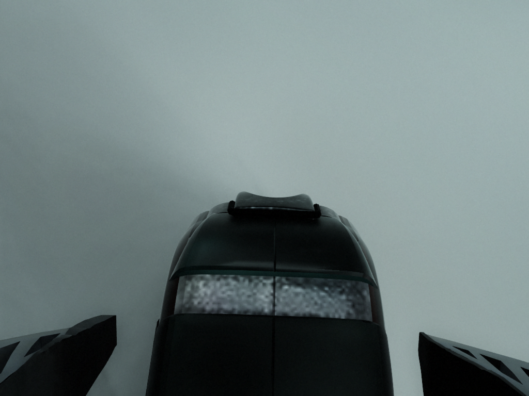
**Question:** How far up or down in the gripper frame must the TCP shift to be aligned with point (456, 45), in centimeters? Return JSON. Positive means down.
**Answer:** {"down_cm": -10.0}

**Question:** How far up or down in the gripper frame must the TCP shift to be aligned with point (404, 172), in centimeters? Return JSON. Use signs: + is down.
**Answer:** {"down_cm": -4.0}

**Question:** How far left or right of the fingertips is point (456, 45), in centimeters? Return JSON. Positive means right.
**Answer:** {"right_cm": 9.9}

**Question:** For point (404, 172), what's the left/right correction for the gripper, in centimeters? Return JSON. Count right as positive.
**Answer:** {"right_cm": 6.0}

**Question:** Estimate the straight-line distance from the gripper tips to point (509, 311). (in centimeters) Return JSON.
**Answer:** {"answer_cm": 10.0}

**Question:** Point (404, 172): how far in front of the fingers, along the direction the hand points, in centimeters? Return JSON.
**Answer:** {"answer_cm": 8.4}

